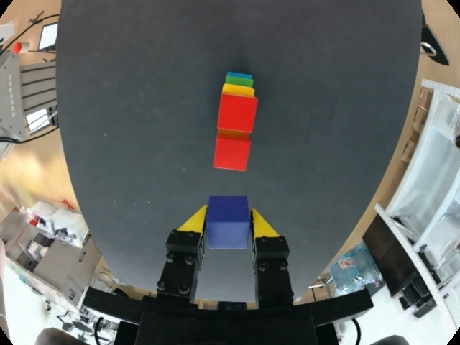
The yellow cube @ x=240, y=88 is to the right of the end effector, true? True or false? True.
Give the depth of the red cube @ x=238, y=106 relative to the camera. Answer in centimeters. 15.0 centimeters.
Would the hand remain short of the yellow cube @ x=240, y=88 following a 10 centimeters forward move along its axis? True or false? False.
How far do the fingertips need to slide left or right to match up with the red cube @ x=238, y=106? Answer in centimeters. Right 0.9 centimeters.
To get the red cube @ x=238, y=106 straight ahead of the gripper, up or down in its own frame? Up.
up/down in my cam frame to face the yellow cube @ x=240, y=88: Up.
